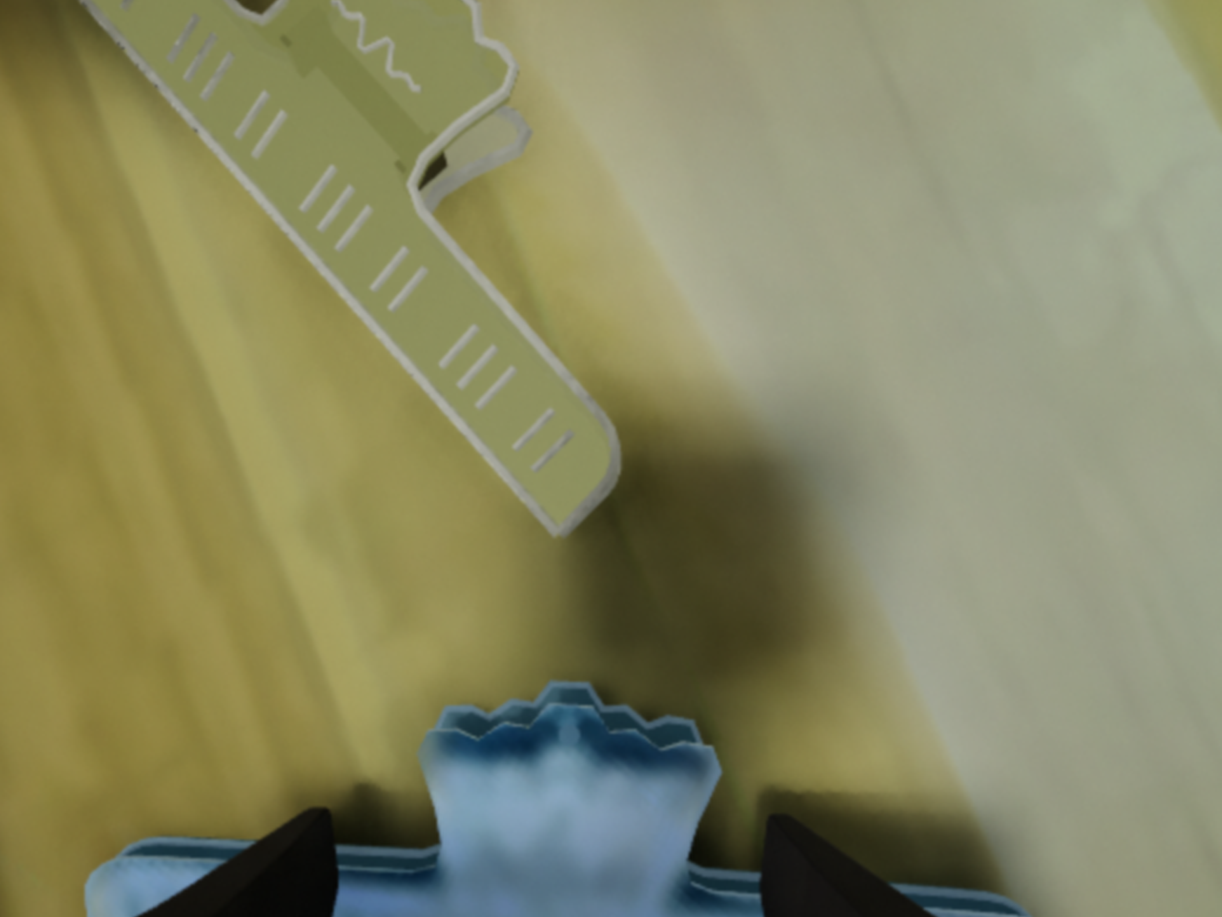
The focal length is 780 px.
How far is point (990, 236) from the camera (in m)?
0.126
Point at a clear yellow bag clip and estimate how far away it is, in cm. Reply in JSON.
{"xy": [424, 104], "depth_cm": 11.7}
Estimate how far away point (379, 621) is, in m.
0.128
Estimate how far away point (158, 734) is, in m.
0.128
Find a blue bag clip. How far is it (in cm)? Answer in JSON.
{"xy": [581, 894], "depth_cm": 11.4}
